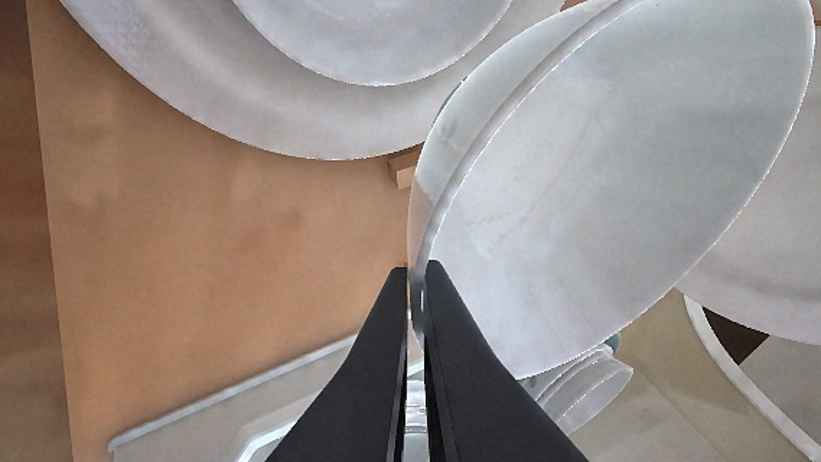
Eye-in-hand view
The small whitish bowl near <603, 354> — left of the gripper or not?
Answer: no
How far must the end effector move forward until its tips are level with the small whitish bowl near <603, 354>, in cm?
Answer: 18 centimetres
